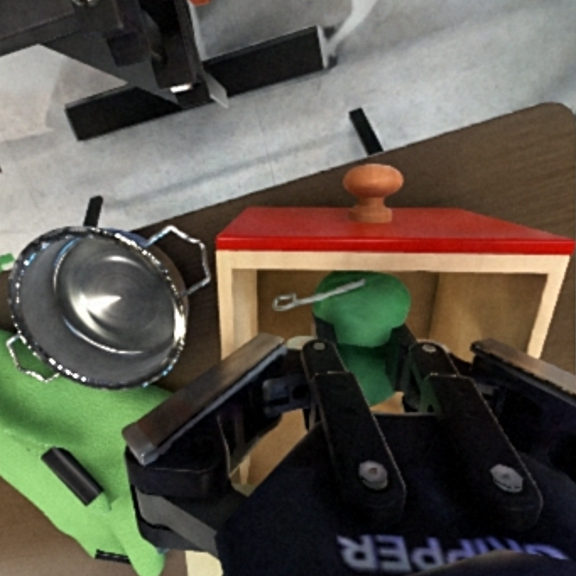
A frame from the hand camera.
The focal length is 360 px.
### Compare the depth of the surface at <407, 372> and the silver pot at <127, 286>. Which is farther?
That's the silver pot at <127, 286>.

### How far does the surface at <389, 103> lie from the point of view of this shot? A rough figure will do.
That's 33 inches.

### distance from camera to the surface at <32, 218>? A rough figure will do.
It's roughly 36 inches from the lens.

